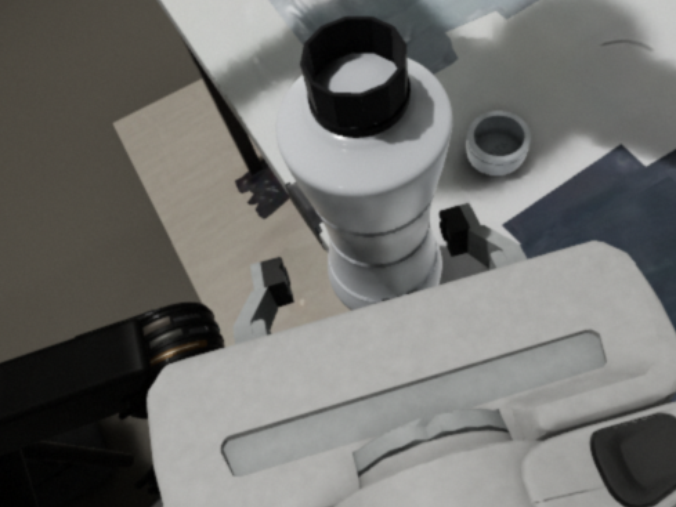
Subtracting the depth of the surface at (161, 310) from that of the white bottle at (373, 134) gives -43.3 cm.
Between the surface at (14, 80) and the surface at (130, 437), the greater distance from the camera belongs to the surface at (14, 80).
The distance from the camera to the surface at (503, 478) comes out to 15.0 cm.
